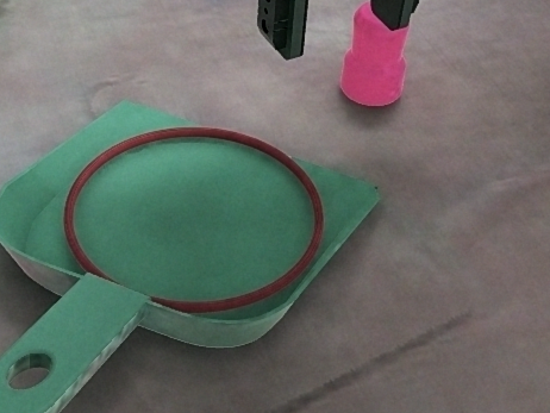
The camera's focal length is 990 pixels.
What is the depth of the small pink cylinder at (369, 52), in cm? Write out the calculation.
Real size ≈ 3.1 cm
Edge pixels: (349, 49), (405, 60)
Apparent size = √((405 - 349)² + (60 - 49)²) = 57 px
Depth = focal length · real size / apparent size = 990 · 3.1 / 57 = 53.8 cm
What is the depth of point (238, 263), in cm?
42.9
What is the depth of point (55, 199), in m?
0.448
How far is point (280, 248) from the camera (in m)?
0.436
